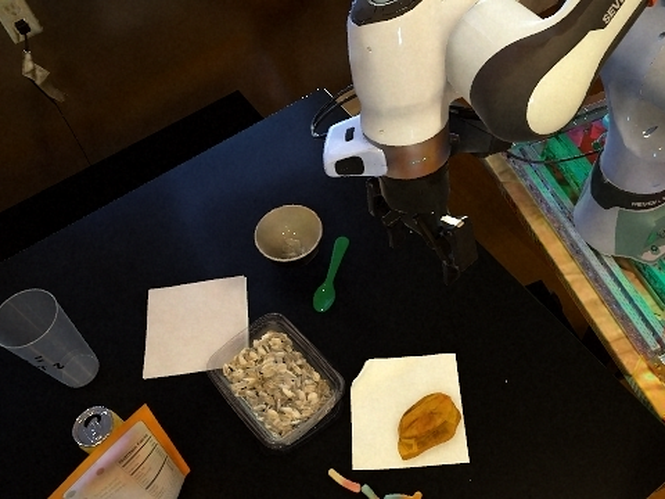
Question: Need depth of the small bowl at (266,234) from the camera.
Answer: Judging by eye, the small bowl at (266,234) is 115.1 centimetres from the camera.

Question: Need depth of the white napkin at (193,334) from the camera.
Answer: Judging by eye, the white napkin at (193,334) is 110.1 centimetres from the camera.

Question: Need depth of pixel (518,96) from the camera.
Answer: Judging by eye, pixel (518,96) is 53.2 centimetres from the camera.

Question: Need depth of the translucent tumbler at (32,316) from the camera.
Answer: Judging by eye, the translucent tumbler at (32,316) is 101.7 centimetres from the camera.

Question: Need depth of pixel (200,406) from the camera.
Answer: Judging by eye, pixel (200,406) is 103.0 centimetres from the camera.

